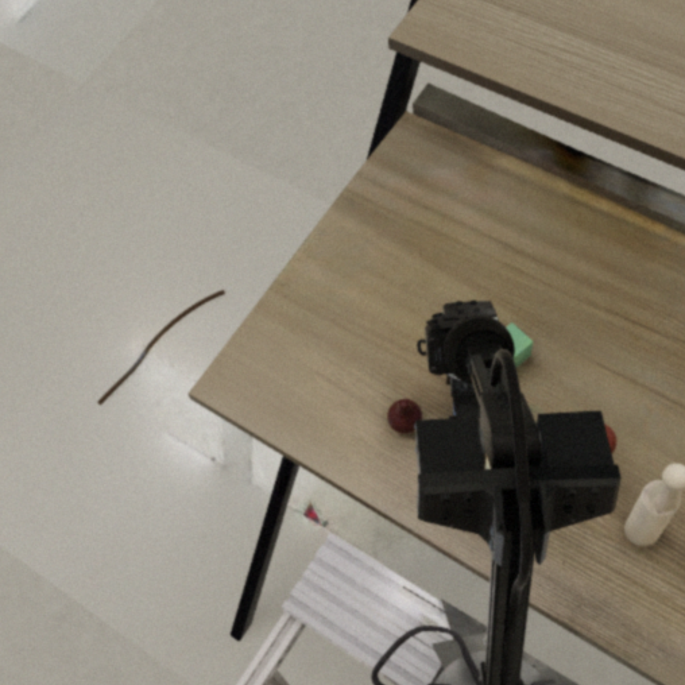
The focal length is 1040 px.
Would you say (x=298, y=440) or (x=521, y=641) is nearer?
(x=521, y=641)

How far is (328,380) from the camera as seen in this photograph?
1.02 metres

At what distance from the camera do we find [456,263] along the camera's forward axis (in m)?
1.07

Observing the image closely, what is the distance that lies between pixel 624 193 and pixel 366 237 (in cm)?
26.8

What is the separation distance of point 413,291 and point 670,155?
0.27 metres

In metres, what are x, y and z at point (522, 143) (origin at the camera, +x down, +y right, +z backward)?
(-0.213, 0.192, -1.126)

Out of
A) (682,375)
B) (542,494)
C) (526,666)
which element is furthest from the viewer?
(682,375)

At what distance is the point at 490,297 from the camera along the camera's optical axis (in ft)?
3.43

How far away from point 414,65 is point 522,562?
28.30 inches

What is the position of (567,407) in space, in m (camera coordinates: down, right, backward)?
(0.061, 0.209, -0.986)

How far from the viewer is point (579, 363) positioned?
1006 millimetres

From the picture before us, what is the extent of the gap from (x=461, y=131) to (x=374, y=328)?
0.871 ft

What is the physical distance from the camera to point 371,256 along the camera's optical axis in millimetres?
1078

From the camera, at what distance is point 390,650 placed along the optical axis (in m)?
0.81

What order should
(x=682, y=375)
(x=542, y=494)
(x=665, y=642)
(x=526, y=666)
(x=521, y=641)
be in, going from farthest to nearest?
1. (x=682, y=375)
2. (x=665, y=642)
3. (x=526, y=666)
4. (x=521, y=641)
5. (x=542, y=494)

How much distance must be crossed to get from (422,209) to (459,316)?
336 millimetres

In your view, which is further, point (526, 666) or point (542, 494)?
point (526, 666)

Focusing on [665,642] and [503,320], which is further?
[503,320]

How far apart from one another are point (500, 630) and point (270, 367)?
0.46 metres

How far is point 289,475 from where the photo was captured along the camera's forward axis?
144.2 cm

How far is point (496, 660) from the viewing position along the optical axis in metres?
0.66

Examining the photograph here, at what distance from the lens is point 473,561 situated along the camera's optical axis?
0.93 m

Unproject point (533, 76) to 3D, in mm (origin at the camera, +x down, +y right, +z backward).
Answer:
(-252, 180, -997)
